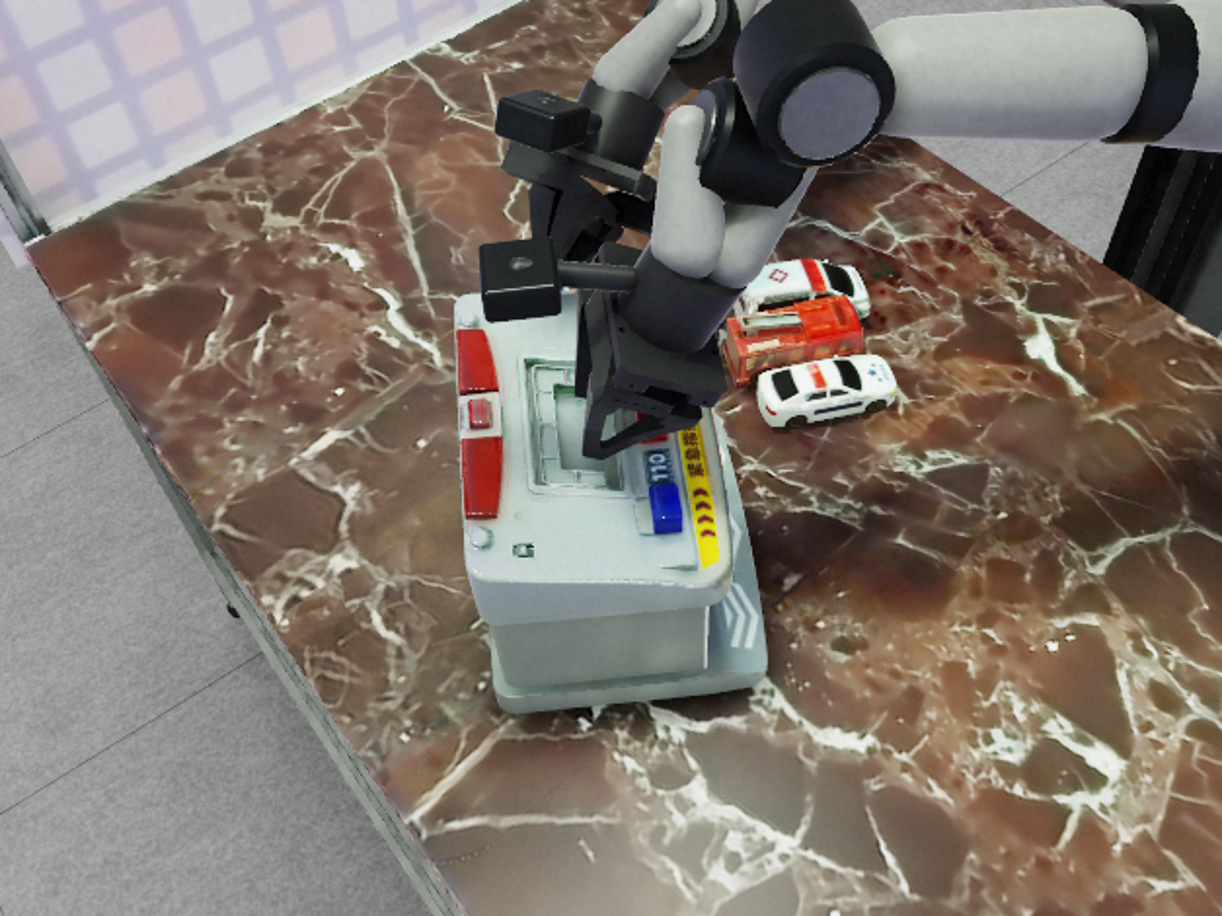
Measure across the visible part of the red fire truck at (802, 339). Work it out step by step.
Actual size ≈ 10.4 cm
Endpoints: (725, 357), (861, 326)
Size in pixels = √((861 - 725)² + (357 - 326)²) = 139 px
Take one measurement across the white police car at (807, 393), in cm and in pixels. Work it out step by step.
Actual size ≈ 10.4 cm
Endpoints: (758, 403), (894, 376)
Size in pixels = √((894 - 758)² + (403 - 376)²) = 139 px
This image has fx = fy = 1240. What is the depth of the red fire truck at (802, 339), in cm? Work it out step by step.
Depth = focal length × actual size / size in pixels = 1240 × 10.4 / 139 = 92.8 cm
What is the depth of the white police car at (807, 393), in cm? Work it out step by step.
Depth = focal length × actual size / size in pixels = 1240 × 10.4 / 139 = 92.8 cm
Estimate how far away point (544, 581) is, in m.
0.71
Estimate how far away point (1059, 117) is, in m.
0.58
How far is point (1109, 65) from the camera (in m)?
0.57
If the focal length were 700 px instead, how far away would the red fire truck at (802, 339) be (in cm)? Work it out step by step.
Depth = focal length × actual size / size in pixels = 700 × 10.4 / 139 = 52.4 cm
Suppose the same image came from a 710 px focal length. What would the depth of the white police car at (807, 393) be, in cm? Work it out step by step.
Depth = focal length × actual size / size in pixels = 710 × 10.4 / 139 = 53.1 cm
